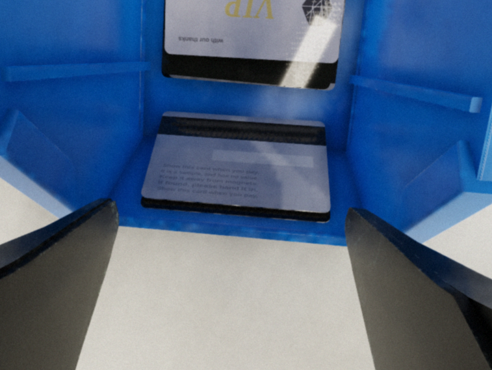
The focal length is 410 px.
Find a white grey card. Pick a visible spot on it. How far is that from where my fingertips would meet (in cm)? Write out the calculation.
Where the fingertips would meet: at (228, 199), depth ~ 14.5 cm
White grey card: at (251, 172), depth ~ 19.2 cm
Ahead = object depth - fingertip depth = 19.2 - 14.5 = 4.7 cm
Right of the fingertips ~ 1.1 cm
Down from the fingertips ~ -0.5 cm
Total distance = sqrt(ahead**2 + right**2 + down**2) = sqrt(4.7**2 + 1.1**2 + (-0.5)**2) = 4.9 cm
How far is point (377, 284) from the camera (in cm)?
12.0
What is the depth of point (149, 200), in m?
0.19
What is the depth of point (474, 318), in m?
0.07
